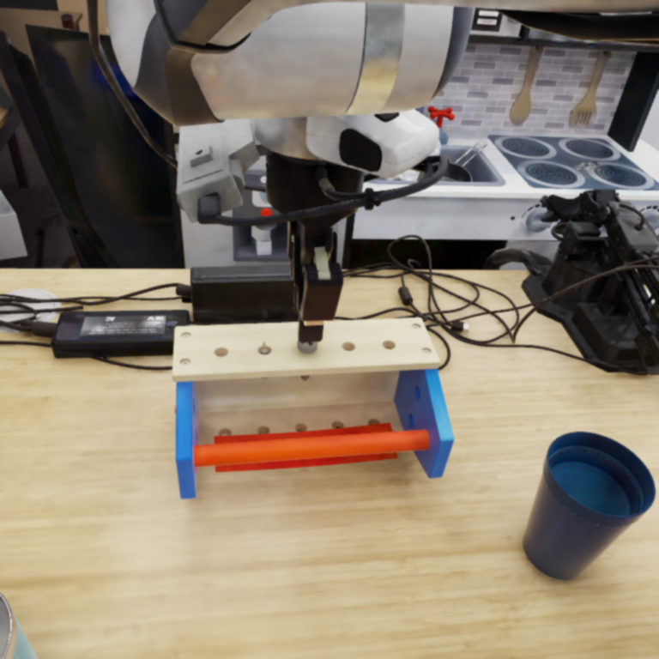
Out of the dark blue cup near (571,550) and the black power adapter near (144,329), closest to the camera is the dark blue cup.
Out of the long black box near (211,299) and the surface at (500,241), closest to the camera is the long black box near (211,299).
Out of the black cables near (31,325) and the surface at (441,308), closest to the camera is the black cables near (31,325).
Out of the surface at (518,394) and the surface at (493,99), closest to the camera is the surface at (518,394).
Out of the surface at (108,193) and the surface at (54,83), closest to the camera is the surface at (54,83).
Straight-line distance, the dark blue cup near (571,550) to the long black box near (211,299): 48.6cm.
